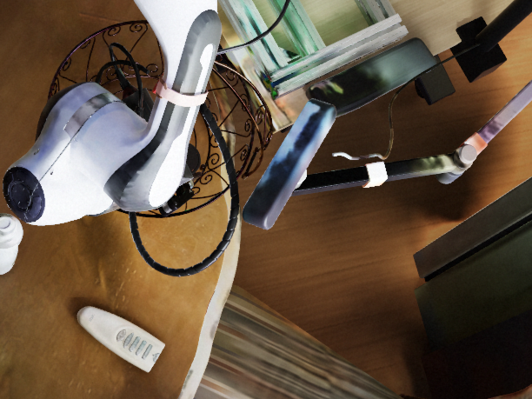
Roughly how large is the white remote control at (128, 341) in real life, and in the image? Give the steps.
True span ~ 13.2 cm
Edges: (78, 311), (157, 358)
Span in the image = sqrt((157 - 78)**2 + (358 - 311)**2) = 92 px
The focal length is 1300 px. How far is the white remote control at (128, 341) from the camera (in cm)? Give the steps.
Depth = focal length * true span / span in the image = 1300 * 13.2 / 92 = 186.5 cm
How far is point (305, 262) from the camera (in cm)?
283.9
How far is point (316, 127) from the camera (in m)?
1.539
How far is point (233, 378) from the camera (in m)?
2.229
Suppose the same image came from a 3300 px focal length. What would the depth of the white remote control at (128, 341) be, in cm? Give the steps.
Depth = focal length * true span / span in the image = 3300 * 13.2 / 92 = 473.5 cm
